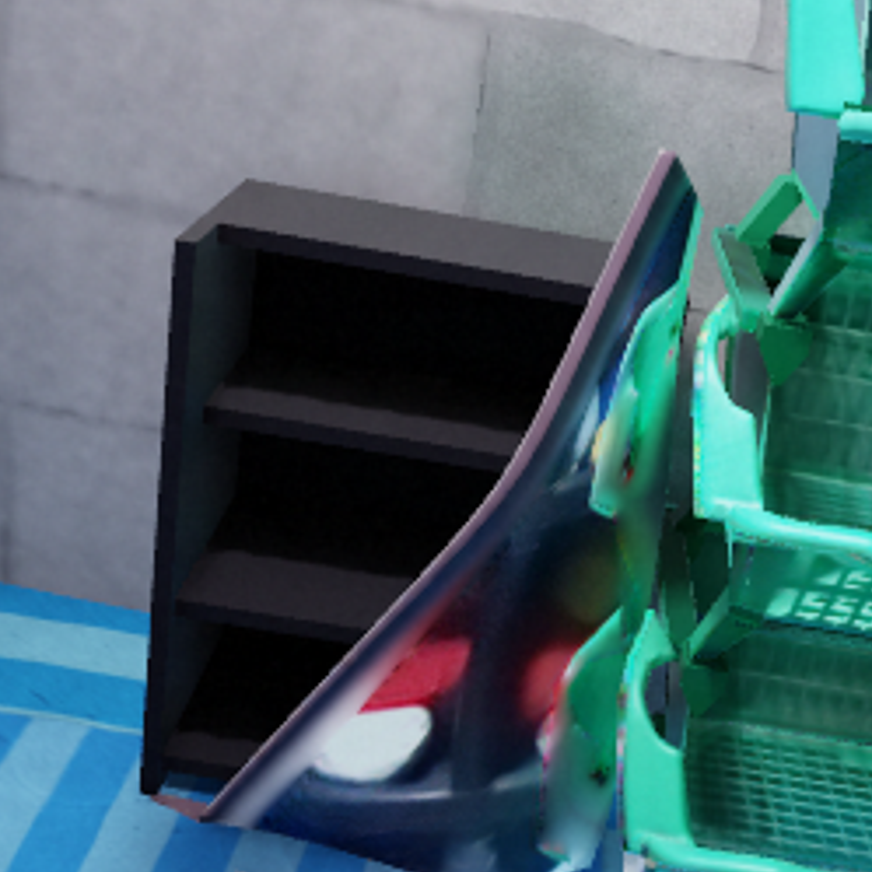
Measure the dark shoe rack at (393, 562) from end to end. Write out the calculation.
Real size ≈ 48.6 cm
Edges: (360, 857), (440, 213)
Size in pixels = √((440 − 360)² + (857 − 213)²) = 649 px
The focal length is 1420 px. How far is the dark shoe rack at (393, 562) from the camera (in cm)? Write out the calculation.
Depth = focal length × real size / size in pixels = 1420 × 48.6 / 649 = 106.3 cm
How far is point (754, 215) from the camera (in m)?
1.050
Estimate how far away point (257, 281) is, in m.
1.147
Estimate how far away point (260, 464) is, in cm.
120.9
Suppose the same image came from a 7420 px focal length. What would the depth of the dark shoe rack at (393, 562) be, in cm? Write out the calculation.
Depth = focal length × real size / size in pixels = 7420 × 48.6 / 649 = 555.6 cm
